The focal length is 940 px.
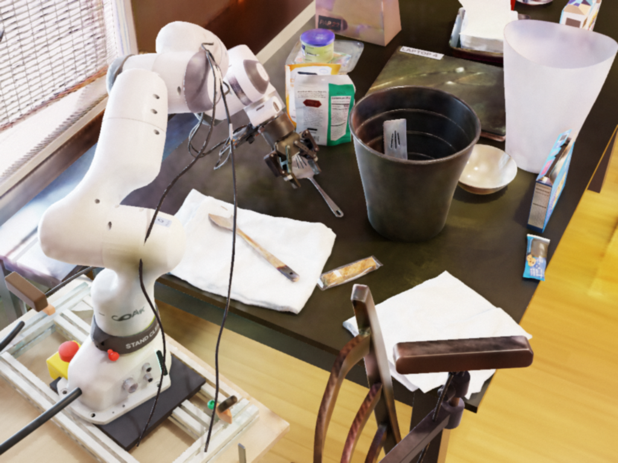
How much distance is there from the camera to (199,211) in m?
2.13

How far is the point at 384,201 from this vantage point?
2.03 meters

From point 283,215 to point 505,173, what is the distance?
1.777ft

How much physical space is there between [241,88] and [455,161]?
0.50m

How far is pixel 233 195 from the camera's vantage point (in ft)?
7.34

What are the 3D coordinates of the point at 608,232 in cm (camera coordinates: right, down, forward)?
(103.1, 0.3, 325.7)

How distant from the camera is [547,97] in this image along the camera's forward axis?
2.13 m

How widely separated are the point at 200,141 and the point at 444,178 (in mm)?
709

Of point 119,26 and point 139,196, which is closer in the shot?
point 139,196

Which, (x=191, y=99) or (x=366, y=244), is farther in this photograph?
(x=366, y=244)

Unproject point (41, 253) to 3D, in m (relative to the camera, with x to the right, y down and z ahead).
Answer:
(-0.719, 0.059, 2.539)

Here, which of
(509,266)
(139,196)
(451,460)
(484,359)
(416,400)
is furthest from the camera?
(451,460)

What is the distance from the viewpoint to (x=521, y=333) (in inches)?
74.52

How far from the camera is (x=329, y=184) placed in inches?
89.26

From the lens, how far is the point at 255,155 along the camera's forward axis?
2349mm

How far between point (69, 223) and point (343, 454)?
597 mm

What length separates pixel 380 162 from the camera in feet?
6.37
